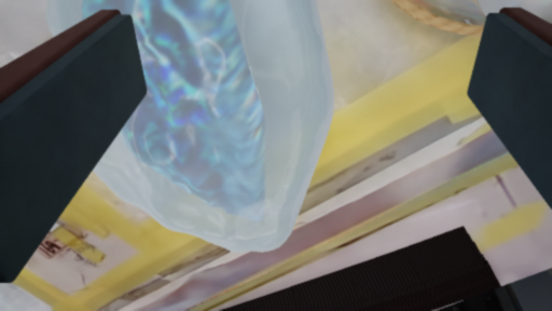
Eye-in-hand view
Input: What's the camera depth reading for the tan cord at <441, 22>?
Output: 182mm
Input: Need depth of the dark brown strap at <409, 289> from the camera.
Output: 318mm
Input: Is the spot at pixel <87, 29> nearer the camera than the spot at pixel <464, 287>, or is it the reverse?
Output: the spot at pixel <87, 29>
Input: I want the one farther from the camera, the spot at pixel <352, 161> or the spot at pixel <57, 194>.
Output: the spot at pixel <352, 161>
